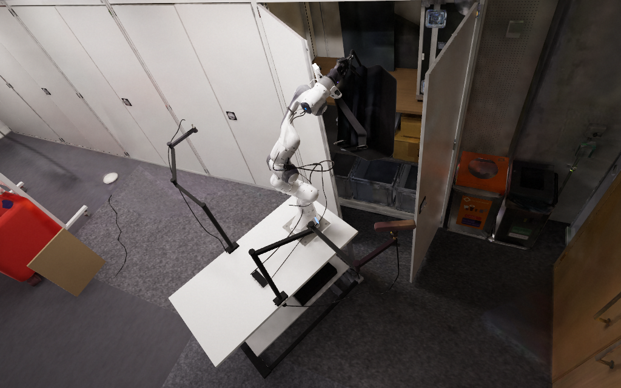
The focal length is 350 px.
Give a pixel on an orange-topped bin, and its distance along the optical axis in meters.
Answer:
(485,207), 2.719 meters

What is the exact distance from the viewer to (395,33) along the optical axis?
2.485 metres

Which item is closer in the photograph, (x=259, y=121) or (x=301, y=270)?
(x=301, y=270)

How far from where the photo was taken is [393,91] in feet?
6.157

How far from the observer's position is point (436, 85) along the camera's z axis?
60.94 inches

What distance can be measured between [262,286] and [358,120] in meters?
1.205

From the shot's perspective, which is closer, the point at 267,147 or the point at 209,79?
the point at 209,79

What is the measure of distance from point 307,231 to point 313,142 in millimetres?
936

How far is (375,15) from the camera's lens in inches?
95.34

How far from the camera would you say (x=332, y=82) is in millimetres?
1676

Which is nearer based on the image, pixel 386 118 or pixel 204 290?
pixel 386 118

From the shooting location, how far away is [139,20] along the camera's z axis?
265.9 cm

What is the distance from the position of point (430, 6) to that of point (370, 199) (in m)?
1.793

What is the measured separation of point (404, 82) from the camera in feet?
8.490

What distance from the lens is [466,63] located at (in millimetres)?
1903

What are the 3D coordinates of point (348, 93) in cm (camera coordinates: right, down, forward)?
(19.1, -50.9, 177.9)

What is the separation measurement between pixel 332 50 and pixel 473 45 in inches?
53.79

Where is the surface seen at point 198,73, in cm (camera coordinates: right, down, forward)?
(-91.1, -97.5, 285.8)

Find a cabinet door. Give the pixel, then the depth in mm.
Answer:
[449, 80], 1713 mm
